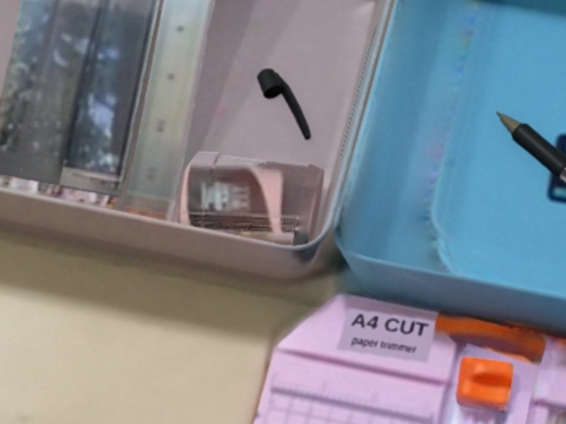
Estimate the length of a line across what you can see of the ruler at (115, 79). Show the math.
True size ≈ 3.3 cm
Edges: (85, 73), (143, 85)
Size in the image = √((143 − 85)² + (85 − 73)²) = 59 px
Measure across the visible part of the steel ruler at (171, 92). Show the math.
True size ≈ 2.8 cm
Edges: (147, 87), (195, 97)
Size in the image = √((195 − 147)² + (97 − 87)²) = 49 px
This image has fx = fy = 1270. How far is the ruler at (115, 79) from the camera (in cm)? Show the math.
Depth = focal length × true size ÷ size in the image = 1270 × 3.3 ÷ 59 = 71.0 cm
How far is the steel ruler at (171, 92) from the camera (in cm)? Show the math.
Depth = focal length × true size ÷ size in the image = 1270 × 2.8 ÷ 49 = 72.6 cm
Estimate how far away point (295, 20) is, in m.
0.746
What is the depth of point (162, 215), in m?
0.703
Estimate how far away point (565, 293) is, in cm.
67.3
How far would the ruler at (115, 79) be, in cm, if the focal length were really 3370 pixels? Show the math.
Depth = focal length × true size ÷ size in the image = 3370 × 3.3 ÷ 59 = 188.5 cm
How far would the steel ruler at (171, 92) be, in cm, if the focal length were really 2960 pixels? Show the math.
Depth = focal length × true size ÷ size in the image = 2960 × 2.8 ÷ 49 = 169.1 cm
